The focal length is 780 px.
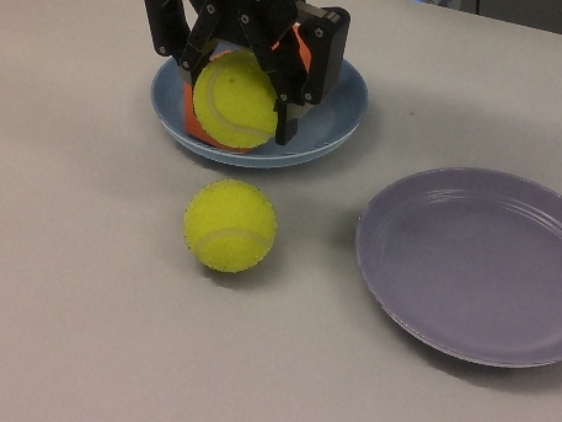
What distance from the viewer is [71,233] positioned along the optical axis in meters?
0.614

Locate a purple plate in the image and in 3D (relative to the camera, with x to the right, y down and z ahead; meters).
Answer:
(556, 302), at (0.203, 0.067, 0.569)

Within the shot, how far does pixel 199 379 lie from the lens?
20.43 inches

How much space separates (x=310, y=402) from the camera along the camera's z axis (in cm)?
50.8

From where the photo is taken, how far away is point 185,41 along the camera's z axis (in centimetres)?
53.8

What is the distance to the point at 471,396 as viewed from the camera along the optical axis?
51.5cm

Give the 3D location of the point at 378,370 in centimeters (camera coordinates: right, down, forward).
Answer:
(6.6, 10.8, 52.8)

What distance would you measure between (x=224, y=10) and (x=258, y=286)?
8.03 inches

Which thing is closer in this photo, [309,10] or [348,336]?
[309,10]

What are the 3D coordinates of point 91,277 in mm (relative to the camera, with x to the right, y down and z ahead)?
(-139, 49, 581)

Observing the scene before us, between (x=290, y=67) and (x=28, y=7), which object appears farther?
(x=28, y=7)

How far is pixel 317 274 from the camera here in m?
0.590

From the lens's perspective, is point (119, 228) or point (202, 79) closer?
point (202, 79)

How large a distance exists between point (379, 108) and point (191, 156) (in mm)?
194

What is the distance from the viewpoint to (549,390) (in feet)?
1.708

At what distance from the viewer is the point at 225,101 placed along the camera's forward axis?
50.8cm

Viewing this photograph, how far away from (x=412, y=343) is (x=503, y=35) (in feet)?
1.527

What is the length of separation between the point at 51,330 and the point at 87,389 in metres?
0.058

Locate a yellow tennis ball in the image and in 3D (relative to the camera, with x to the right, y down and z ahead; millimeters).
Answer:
(239, 80), at (-27, -85, 507)
